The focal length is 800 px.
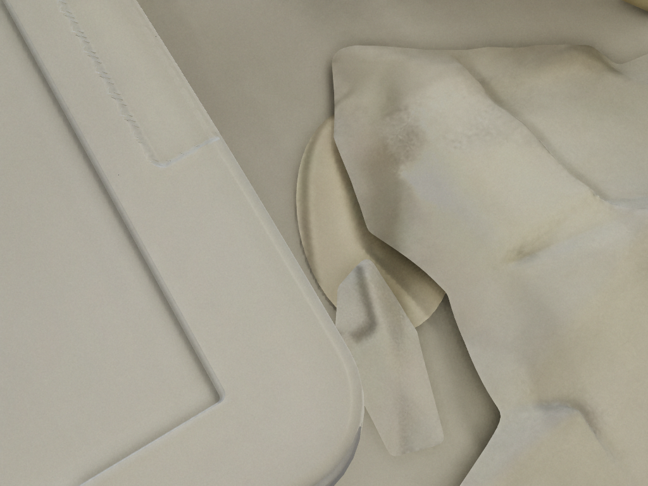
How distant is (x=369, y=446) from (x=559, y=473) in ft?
0.198

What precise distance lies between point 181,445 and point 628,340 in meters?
0.153

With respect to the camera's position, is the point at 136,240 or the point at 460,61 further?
the point at 460,61

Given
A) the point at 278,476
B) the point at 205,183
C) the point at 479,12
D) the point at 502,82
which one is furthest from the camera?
the point at 479,12

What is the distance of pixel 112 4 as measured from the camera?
0.609ft

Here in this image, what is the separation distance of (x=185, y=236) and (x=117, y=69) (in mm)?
45

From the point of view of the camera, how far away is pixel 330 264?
28.3 cm

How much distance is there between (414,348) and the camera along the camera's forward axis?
0.269 meters

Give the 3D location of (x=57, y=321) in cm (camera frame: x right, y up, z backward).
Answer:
(-5.4, -1.6, -16.3)

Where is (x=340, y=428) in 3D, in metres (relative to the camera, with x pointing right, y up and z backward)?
(0.003, -0.034, -0.147)

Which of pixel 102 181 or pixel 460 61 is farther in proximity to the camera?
pixel 460 61

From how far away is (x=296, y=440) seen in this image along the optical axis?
0.480ft

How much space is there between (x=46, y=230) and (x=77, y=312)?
2.0 cm

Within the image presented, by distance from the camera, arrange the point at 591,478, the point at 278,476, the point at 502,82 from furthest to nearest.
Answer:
the point at 502,82
the point at 591,478
the point at 278,476

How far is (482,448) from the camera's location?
0.259 m

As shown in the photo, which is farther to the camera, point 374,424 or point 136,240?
point 374,424

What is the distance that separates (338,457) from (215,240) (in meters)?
0.049

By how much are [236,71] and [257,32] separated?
20mm

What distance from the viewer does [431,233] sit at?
26.7 centimetres

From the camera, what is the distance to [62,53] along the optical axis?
7.08 inches

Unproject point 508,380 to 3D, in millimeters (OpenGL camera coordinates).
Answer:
(57, -42, -245)

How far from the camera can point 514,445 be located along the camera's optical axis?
23.5 centimetres

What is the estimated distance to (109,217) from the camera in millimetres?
171
